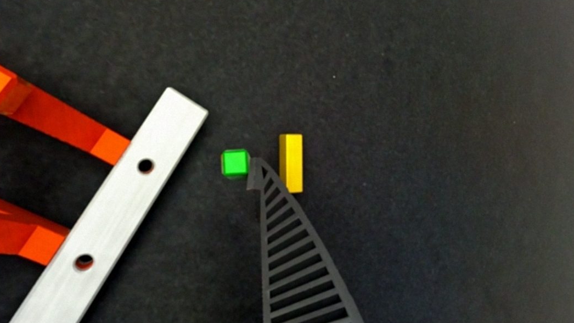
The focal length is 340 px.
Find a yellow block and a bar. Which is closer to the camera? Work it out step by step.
Yellow block: at (292, 175), depth ≈ 15.1 cm
Bar: at (164, 141), depth ≈ 12.5 cm
Compare the depths: 12.5 < 15.1
Closer to the camera: bar
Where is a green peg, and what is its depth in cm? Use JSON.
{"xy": [235, 162], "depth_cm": 9.9}
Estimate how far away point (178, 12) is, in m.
0.141
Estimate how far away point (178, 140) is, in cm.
12.8
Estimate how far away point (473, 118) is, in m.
0.216
